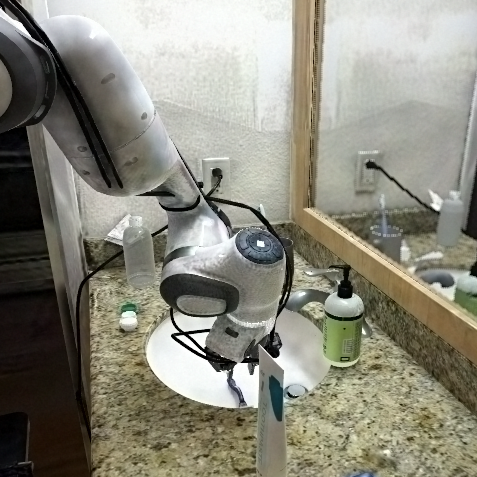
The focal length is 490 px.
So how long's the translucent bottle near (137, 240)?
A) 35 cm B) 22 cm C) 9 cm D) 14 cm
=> D)
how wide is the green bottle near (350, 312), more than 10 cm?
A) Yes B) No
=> B)
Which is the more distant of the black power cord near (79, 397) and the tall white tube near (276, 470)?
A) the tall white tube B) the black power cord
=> B)
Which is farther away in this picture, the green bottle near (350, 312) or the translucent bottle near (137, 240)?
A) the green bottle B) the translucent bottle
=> B)
